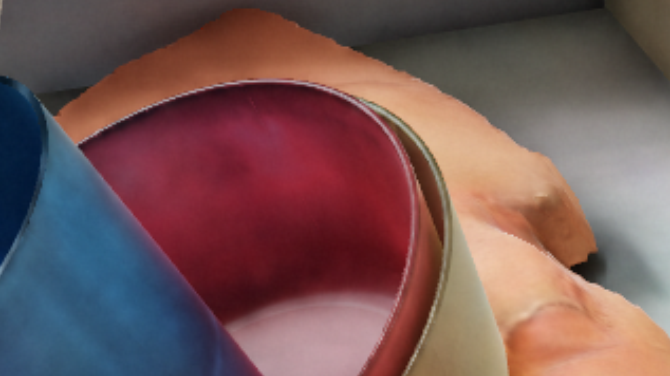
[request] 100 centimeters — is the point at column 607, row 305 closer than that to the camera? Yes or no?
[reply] yes
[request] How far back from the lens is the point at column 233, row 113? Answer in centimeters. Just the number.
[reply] 51
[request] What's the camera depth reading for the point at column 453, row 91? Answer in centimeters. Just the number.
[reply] 69
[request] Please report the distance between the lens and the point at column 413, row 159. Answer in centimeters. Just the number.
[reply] 48
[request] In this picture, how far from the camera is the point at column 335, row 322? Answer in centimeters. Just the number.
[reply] 52
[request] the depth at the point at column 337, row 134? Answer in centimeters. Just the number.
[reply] 50
